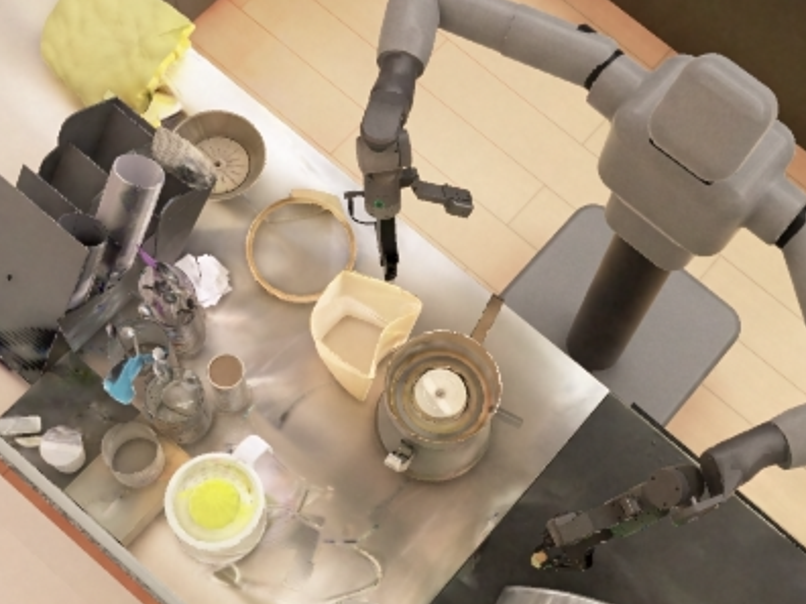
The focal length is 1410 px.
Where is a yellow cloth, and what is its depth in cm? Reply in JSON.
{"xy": [123, 41], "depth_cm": 261.2}
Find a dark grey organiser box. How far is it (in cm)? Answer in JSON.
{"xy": [149, 186], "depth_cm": 235.0}
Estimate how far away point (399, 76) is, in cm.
215.4
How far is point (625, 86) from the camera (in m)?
2.226
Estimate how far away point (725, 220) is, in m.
2.187
